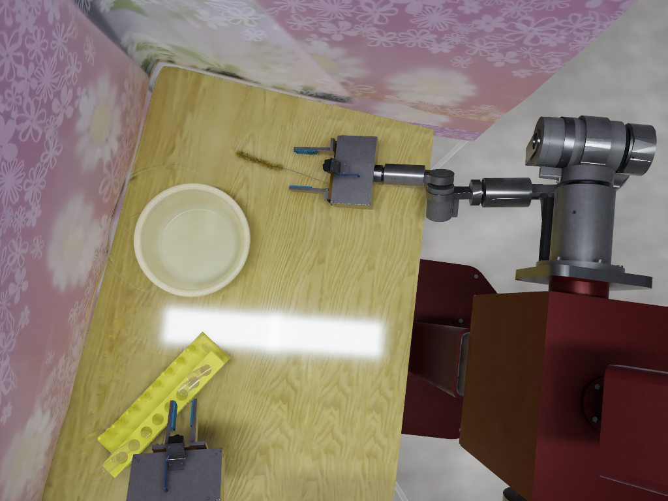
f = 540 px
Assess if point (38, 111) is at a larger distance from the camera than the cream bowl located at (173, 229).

No

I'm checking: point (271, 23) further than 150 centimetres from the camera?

No

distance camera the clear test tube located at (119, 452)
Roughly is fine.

It's roughly 94 centimetres from the lens.

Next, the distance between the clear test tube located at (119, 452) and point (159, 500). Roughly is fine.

Straight line: 15 centimetres.

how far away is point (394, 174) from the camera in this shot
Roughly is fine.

Depth: 109 centimetres.

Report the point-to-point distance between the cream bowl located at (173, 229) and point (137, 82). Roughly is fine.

Just about 32 centimetres.

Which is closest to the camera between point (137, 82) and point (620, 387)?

Pretty sure it's point (620, 387).

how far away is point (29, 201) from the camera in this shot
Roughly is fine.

It's roughly 82 centimetres from the lens.

